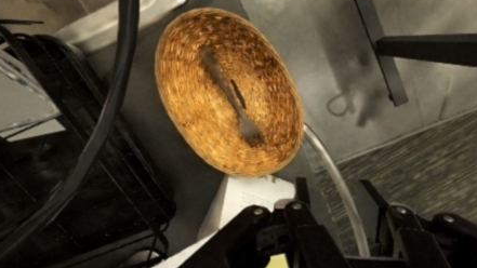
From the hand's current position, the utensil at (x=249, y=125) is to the left.
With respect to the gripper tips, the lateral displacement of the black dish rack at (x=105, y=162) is twenty-two centimetres to the left.
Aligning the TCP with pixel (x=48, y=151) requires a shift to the left.
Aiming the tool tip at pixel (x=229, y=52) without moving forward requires eleven centimetres to the left and eleven centimetres up.
